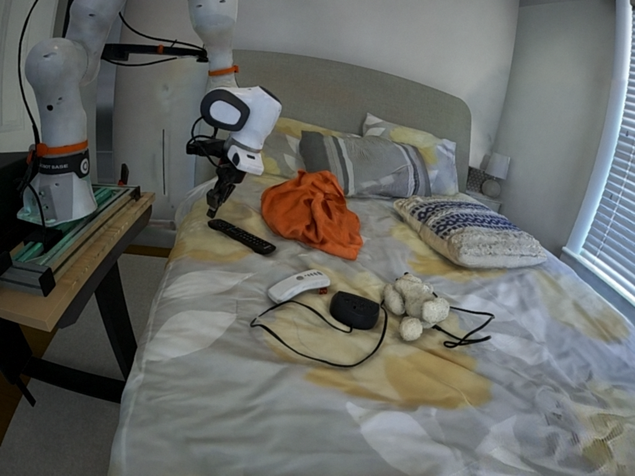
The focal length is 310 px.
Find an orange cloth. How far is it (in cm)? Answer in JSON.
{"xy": [321, 225], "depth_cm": 75.9}
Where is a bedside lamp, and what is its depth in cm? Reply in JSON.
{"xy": [500, 167], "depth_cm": 184.5}
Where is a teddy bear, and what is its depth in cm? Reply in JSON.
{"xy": [408, 284], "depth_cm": 60.8}
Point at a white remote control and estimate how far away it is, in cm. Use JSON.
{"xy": [301, 279], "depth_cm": 62.1}
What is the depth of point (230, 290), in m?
0.585
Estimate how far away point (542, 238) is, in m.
1.604
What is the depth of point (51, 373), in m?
0.779
